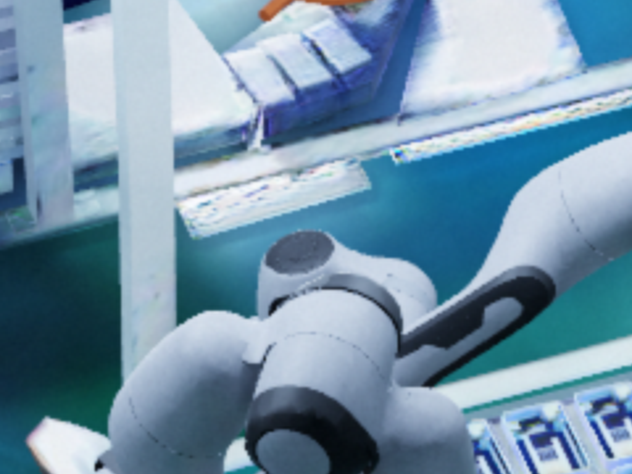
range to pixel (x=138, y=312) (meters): 4.35
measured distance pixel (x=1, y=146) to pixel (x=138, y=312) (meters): 0.54
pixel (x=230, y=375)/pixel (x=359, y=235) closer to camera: pixel (x=230, y=375)
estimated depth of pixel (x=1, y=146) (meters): 4.82
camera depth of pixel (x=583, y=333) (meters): 4.73
